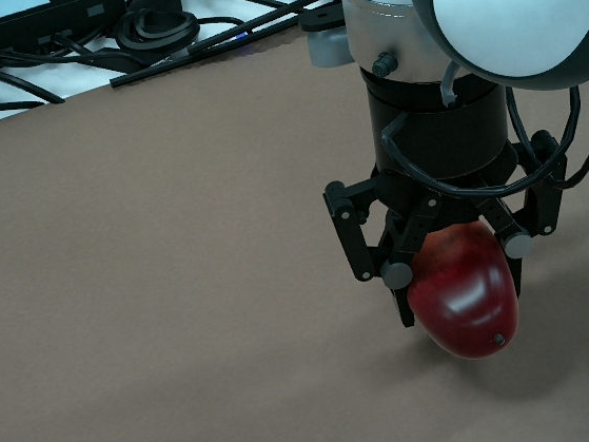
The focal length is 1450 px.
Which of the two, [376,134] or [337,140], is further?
[337,140]

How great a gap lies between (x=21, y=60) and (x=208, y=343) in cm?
40.4

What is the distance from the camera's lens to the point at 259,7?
4.217 ft

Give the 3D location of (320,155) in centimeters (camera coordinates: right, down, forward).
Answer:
(2.0, -4.9, 108.8)

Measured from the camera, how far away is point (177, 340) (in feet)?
3.10

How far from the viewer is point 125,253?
1022 millimetres

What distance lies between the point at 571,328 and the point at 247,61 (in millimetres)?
415

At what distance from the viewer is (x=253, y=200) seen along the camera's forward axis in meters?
1.05

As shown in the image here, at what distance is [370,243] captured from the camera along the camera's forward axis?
100.0 centimetres

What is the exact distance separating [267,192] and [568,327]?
258 mm

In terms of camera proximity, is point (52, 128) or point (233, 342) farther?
point (52, 128)

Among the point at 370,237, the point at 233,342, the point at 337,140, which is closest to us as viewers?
the point at 233,342

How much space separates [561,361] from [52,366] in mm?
324

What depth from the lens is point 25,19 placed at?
1.23 meters

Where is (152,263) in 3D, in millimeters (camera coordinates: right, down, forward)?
(-99, 29, 1010)

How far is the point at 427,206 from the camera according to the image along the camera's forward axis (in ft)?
2.68

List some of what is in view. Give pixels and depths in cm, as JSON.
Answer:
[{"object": "electronic components", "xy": [141, 31], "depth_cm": 122.8}]

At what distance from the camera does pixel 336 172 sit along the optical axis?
3.508 feet
